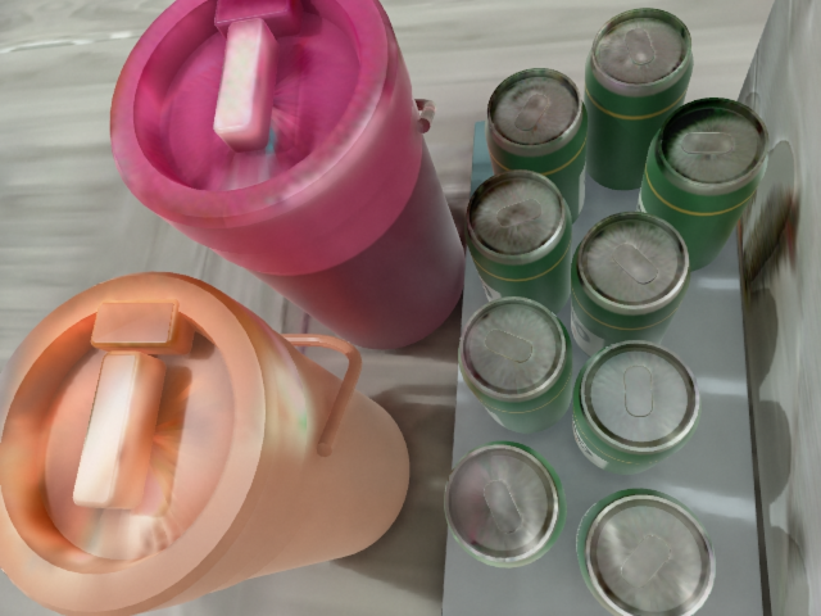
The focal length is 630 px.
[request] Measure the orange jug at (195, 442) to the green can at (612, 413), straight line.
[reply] About 182 millimetres.
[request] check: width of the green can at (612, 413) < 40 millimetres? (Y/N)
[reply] N.
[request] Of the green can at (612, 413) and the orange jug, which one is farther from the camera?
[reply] The green can.
